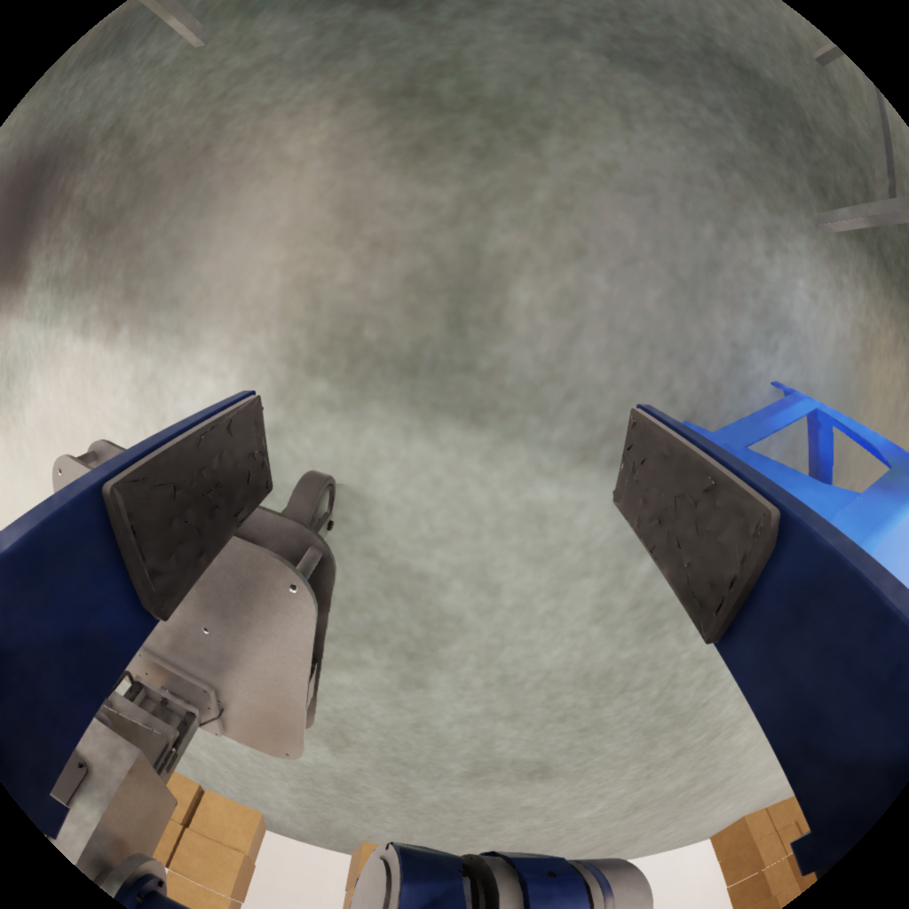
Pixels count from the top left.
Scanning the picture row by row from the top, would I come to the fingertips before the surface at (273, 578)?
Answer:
Yes.
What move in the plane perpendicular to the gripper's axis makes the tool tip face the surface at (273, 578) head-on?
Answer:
21 cm left, then 25 cm down.
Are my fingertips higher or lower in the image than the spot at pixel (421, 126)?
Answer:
Lower.
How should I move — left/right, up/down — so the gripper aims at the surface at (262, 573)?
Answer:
23 cm left, then 25 cm down.
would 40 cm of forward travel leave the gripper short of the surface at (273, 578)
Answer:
No.
